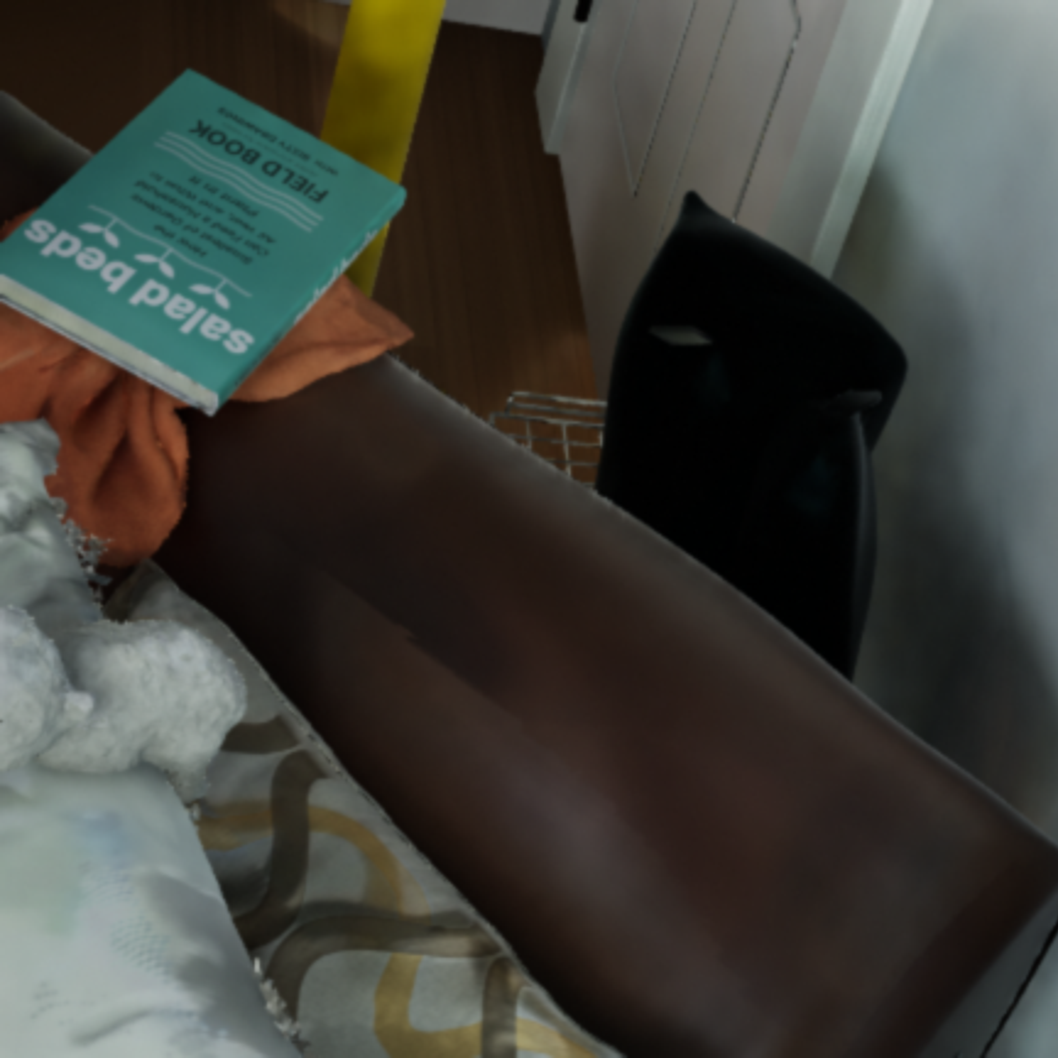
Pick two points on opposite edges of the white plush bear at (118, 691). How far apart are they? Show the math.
Physical span ≈ 7.8 cm
Edge pixels: (106, 773), (129, 622)
Apparent span = √((129 - 106)² + (773 - 622)²) = 153 px
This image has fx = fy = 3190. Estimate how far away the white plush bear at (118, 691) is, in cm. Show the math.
Depth = focal length × physical span / apparent span = 3190 × 7.8 / 153 = 162.6 cm
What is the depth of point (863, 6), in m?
2.56
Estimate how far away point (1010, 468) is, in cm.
221.4
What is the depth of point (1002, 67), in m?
2.31
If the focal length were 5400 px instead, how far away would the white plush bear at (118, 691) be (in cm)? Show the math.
Depth = focal length × physical span / apparent span = 5400 × 7.8 / 153 = 275.3 cm
